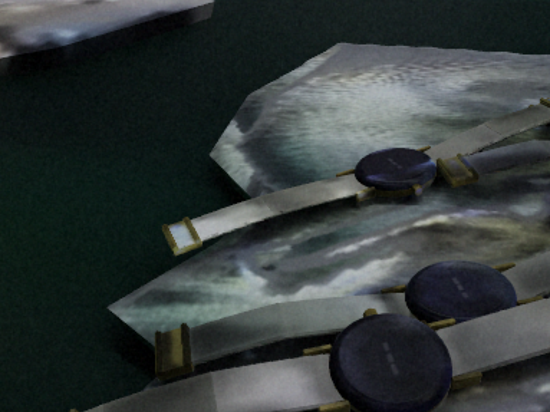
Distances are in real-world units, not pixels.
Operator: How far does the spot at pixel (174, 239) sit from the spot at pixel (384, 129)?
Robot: Straight line: 5.4 in.
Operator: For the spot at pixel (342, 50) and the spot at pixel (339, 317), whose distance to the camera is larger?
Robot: It would be the spot at pixel (342, 50).
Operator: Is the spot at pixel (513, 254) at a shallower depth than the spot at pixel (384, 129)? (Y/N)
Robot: Y
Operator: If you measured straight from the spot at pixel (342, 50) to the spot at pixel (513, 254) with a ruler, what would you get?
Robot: Somewhere around 10.0 in.
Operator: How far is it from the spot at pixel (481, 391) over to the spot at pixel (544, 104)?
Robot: The distance is about 6.9 in.
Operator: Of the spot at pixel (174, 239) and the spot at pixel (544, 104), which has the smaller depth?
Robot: Closer: the spot at pixel (174, 239)
